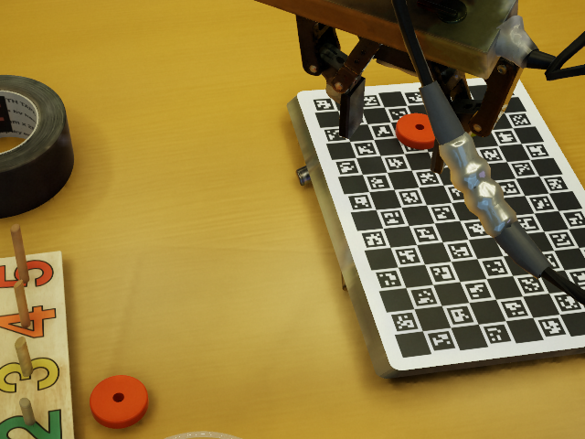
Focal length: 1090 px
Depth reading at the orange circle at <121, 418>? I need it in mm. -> 701 mm
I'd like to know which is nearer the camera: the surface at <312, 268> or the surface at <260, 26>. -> the surface at <312, 268>
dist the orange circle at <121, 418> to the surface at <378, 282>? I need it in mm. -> 202 mm
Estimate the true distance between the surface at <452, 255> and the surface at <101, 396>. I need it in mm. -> 270 mm
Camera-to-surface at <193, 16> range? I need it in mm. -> 1033 mm
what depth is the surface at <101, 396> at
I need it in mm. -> 713 mm
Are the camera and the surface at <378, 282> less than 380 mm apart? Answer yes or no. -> no
